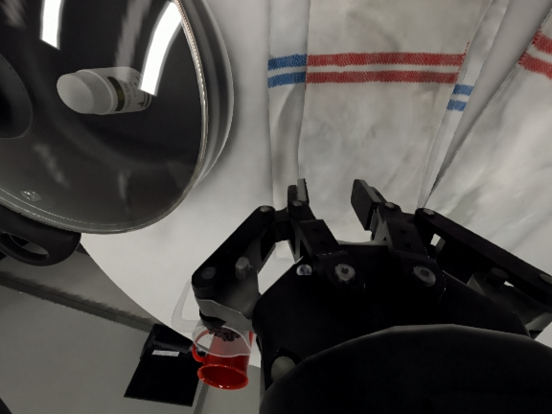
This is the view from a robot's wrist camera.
Question: Please tell me the depth of the spot at pixel column 247, row 229 as seen from the camera. I need it in meters. Roughly is fine. Tell me briefly.
Answer: The spot at pixel column 247, row 229 appears at a camera distance of 0.10 metres.

Question: Please tell me the depth of the spot at pixel column 431, row 157 as seen from the camera. I need it in meters. Roughly is fine. Tell me briefly.
Answer: The spot at pixel column 431, row 157 appears at a camera distance of 0.23 metres.

Question: Please tell me the depth of the spot at pixel column 393, row 149 as seen from the camera. I need it in meters. Roughly is fine. Tell me briefly.
Answer: The spot at pixel column 393, row 149 appears at a camera distance of 0.23 metres.

Question: Please tell me the depth of the spot at pixel column 392, row 188 as seen from the camera. I need it in meters. Roughly is fine. Tell me briefly.
Answer: The spot at pixel column 392, row 188 appears at a camera distance of 0.26 metres.

Question: Please tell me the depth of the spot at pixel column 447, row 305 as seen from the camera. I need it in meters. Roughly is fine. Tell me briefly.
Answer: The spot at pixel column 447, row 305 appears at a camera distance of 0.07 metres.

Question: Please tell me the depth of the spot at pixel column 473, row 55 as seen from the camera. I need it in meters. Roughly is fine. Tell me briefly.
Answer: The spot at pixel column 473, row 55 appears at a camera distance of 0.18 metres.

